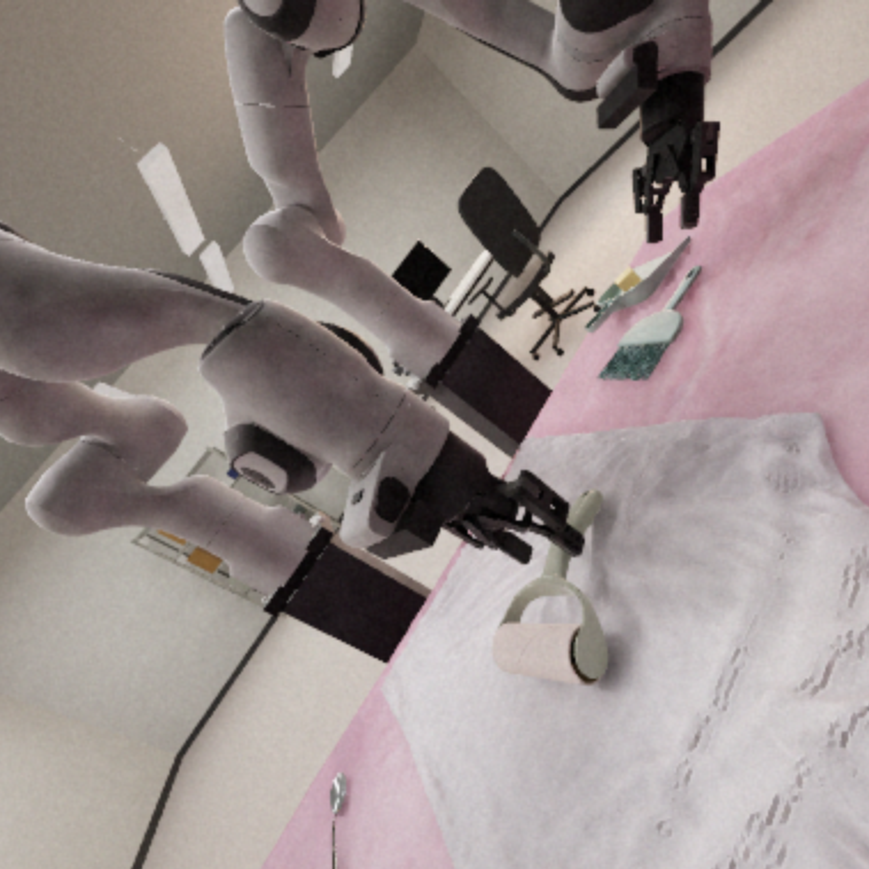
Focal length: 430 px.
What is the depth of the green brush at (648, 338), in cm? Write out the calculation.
Real span: about 19.1 cm
Edges: (620, 380), (699, 266)
Apparent span = sqrt((699 - 620)^2 + (380 - 266)^2) = 139 px
Distance from the camera = focal length * real span / apparent span = 430 * 19.1 / 139 = 59.1 cm
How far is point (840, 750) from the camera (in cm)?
20.7
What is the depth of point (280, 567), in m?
0.754
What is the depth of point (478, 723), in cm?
42.9
